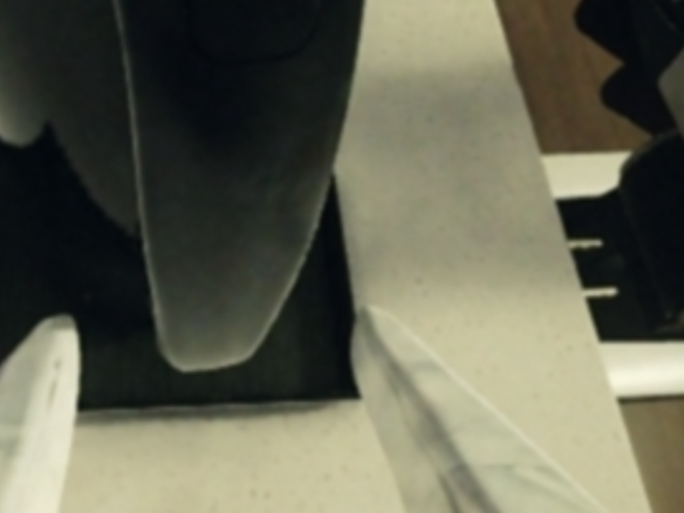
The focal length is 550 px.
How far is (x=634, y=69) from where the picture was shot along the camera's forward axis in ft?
1.940

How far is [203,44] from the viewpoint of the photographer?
6.4 cm

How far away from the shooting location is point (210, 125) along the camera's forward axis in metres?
0.070

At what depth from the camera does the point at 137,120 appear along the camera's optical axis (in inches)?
2.77

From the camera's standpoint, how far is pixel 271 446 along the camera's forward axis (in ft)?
0.883

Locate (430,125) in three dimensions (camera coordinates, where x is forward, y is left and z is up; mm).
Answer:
(387, -43, 77)

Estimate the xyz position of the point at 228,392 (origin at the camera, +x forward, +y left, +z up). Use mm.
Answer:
(270, 61, -70)

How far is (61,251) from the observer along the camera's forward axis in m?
0.215

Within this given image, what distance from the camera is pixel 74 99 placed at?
13.4 cm

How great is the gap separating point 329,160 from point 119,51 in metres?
0.068

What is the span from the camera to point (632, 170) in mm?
545

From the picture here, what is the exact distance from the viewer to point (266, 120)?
0.073m

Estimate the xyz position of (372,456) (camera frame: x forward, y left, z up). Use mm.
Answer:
(283, -11, -102)
